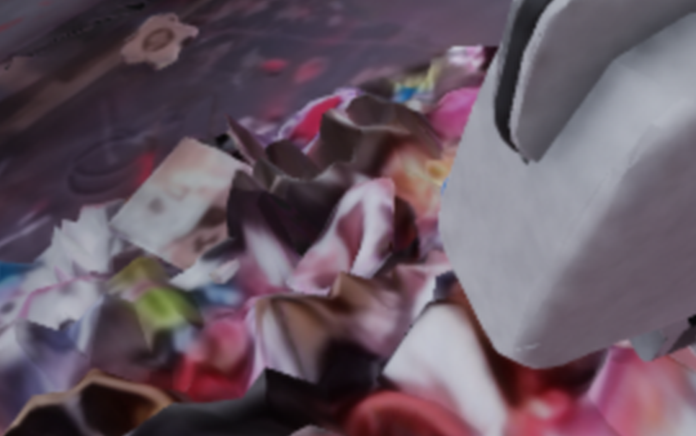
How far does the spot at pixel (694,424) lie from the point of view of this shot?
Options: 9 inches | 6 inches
9 inches
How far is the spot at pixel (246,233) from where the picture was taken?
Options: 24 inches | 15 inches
15 inches
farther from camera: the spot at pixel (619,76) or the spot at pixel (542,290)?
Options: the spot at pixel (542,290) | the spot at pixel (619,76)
the spot at pixel (542,290)
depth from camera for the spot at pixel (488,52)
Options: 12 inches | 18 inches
18 inches
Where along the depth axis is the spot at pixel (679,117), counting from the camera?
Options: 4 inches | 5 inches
4 inches
